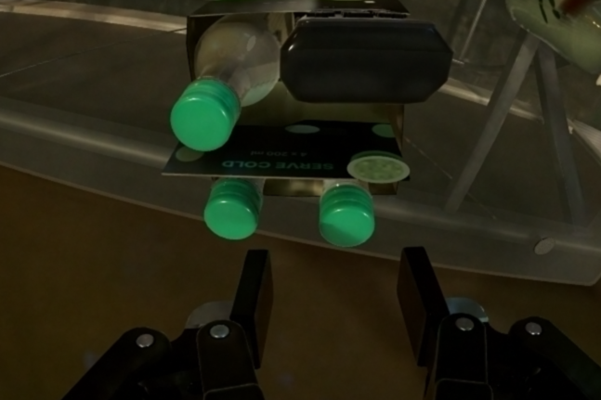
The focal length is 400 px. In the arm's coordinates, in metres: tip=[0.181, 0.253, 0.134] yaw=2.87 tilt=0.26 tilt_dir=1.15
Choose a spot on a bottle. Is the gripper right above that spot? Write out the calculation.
Bottle: pixel (574, 26)
Going straight down, the gripper lands at: (335, 138)
Error right in the image ≈ 0.132 m
Error up in the image ≈ 0.071 m
Image right, in the arm's axes = (cos(yaw), sin(yaw)) = (cos(2.87), sin(2.87)) = (-0.963, 0.268)
Image up, in the arm's axes = (-sin(yaw), cos(yaw)) = (-0.268, -0.963)
Move = error right * image right + error up * image up = 0.132 * (-0.963, 0.268) + 0.071 * (-0.268, -0.963) = (-0.146, -0.033) m
Goal = tip + move = (0.181, 0.253) + (-0.146, -0.033) = (0.035, 0.220) m
Distance to move = sqrt((-0.146)^2 + (-0.033)^2) = 0.150 m
Lined up (within 0.02 m)? 0.150 >= 0.02, so no
